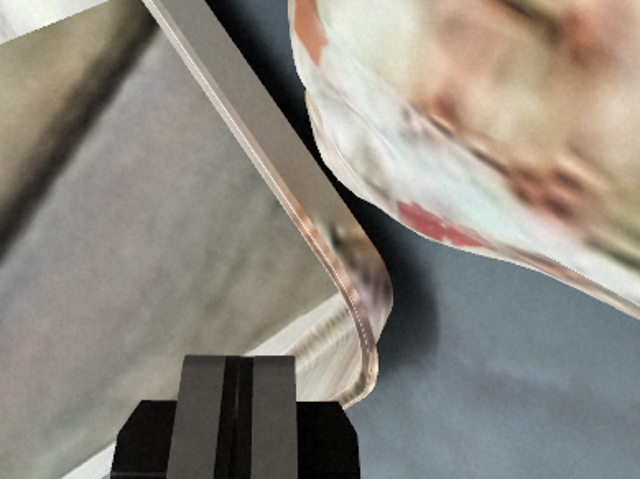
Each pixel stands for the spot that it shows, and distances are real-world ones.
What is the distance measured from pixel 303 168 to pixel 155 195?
41mm

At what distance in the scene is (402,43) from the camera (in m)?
0.194

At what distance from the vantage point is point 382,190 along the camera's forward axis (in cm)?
22.8

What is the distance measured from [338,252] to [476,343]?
4.4 centimetres

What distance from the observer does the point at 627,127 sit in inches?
6.68

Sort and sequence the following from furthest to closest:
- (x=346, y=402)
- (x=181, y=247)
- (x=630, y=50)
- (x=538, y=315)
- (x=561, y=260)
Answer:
(x=346, y=402) > (x=181, y=247) > (x=538, y=315) > (x=561, y=260) > (x=630, y=50)

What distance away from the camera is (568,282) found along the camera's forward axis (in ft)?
0.692

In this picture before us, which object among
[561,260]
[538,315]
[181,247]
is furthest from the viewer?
[181,247]

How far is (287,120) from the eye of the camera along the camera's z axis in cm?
29.1

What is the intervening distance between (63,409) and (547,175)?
5.04 inches

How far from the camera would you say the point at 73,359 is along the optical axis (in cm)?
25.0

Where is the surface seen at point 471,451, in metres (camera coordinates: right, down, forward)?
(0.044, 0.061, 0.304)

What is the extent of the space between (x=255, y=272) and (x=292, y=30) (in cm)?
7.7

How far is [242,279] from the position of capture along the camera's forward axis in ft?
0.913

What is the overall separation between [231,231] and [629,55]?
140 mm

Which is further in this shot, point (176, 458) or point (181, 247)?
point (181, 247)

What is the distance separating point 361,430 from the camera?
347 mm

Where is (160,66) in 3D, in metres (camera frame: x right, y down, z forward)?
(-0.045, -0.049, 0.294)

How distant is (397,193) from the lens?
224 mm

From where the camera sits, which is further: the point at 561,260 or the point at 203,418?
the point at 561,260

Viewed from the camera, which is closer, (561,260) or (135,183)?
(561,260)

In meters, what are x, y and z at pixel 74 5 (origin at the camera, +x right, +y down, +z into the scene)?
(-0.084, -0.080, 0.351)
